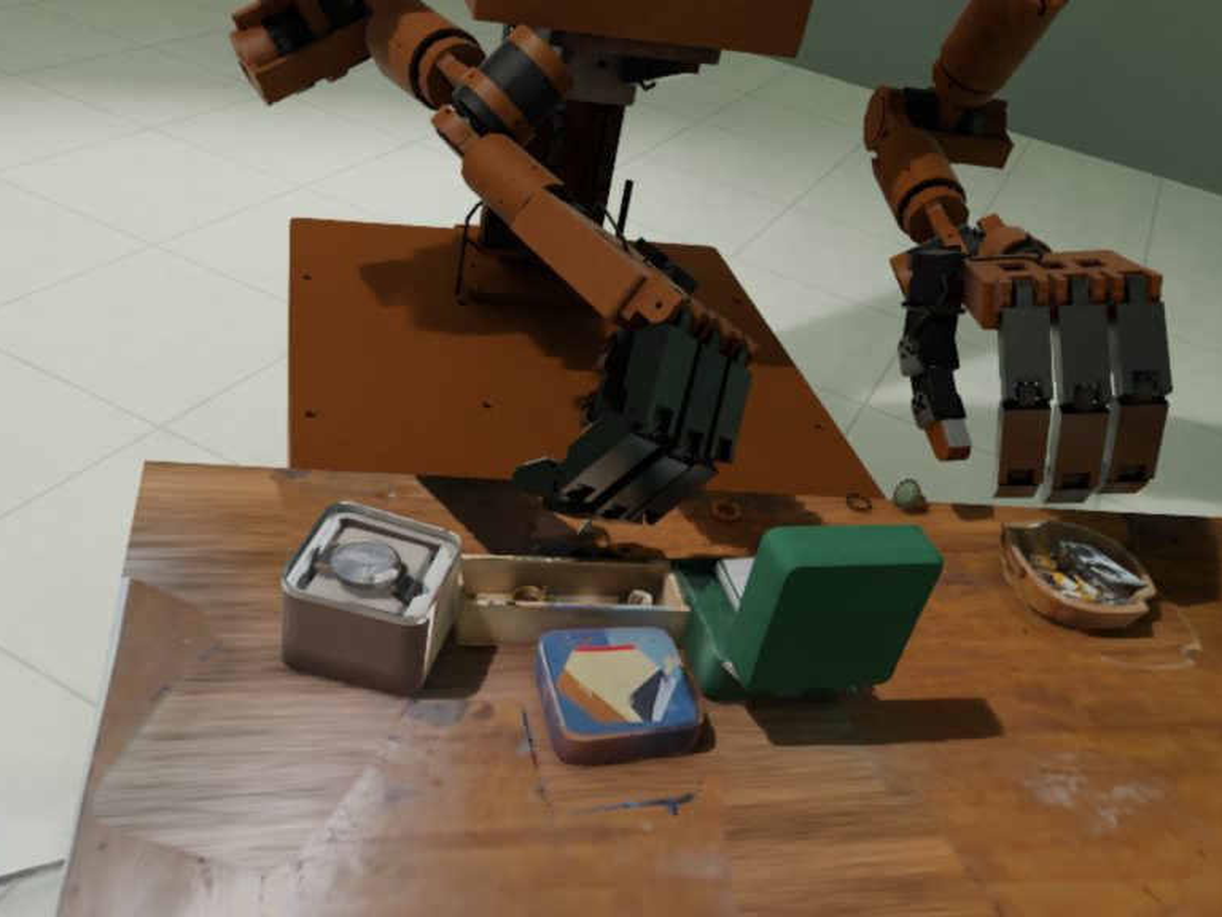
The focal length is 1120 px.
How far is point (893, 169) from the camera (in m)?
1.177
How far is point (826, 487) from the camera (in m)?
1.124
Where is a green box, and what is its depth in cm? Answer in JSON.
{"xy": [782, 647], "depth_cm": 64.4}
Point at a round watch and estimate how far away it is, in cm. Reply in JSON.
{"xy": [373, 564], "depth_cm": 66.1}
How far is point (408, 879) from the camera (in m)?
0.577
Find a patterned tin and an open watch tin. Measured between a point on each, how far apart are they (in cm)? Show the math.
Patterned tin: pixel (648, 685), depth: about 68.8 cm
Open watch tin: pixel (381, 643), depth: about 65.1 cm
Offset across the image: about 16.0 cm
Depth offset = 68.8 - 65.1 = 3.7 cm
Total distance = sqrt(offset across the image^2 + depth offset^2) = sqrt(16.0^2 + 3.7^2) = 16.4 cm
